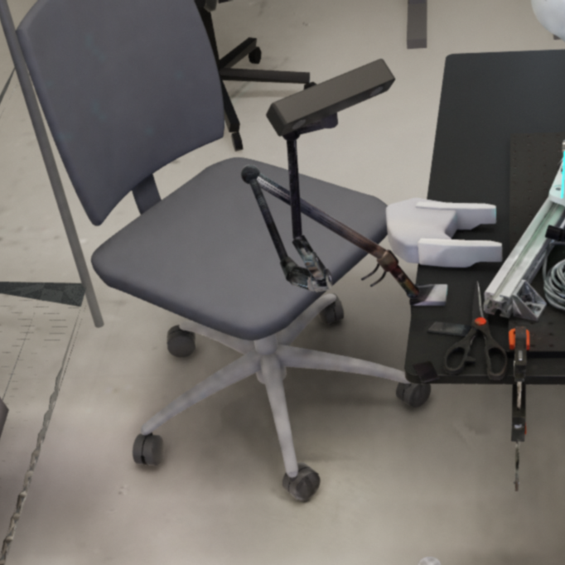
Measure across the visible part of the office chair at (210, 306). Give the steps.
Actual size: about 106.2 cm
Opposite edges: (28, 10), (319, 483)
Size in pixels = sqrt((319 - 28)^2 + (483 - 10)^2) = 555 px
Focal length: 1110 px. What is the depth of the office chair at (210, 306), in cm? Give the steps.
Distance = focal length * actual size / size in pixels = 1110 * 106.2 / 555 = 212.4 cm
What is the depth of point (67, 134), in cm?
206.0
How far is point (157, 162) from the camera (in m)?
2.317
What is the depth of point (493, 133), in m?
2.002
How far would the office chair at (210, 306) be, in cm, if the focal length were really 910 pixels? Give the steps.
Distance = focal length * actual size / size in pixels = 910 * 106.2 / 555 = 174.1 cm
